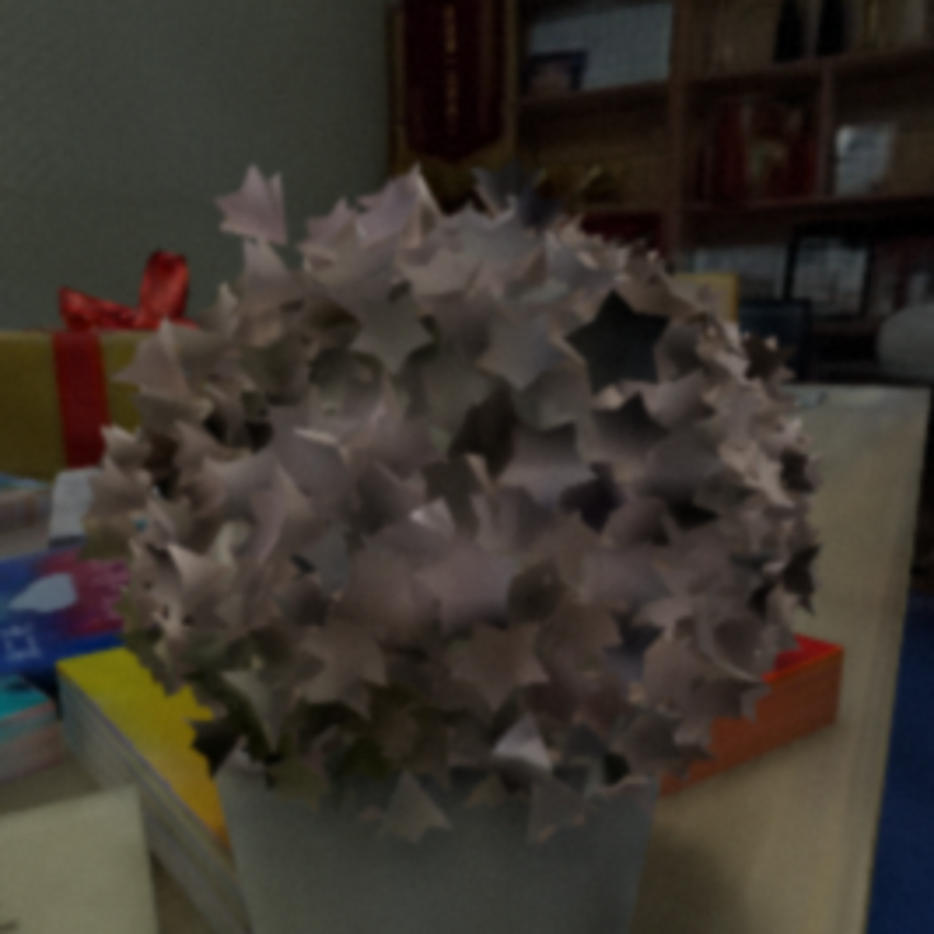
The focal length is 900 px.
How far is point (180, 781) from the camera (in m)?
0.234
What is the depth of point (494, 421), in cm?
11.8
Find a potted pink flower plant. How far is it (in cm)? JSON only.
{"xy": [414, 519], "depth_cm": 10.8}
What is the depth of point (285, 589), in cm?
11.9
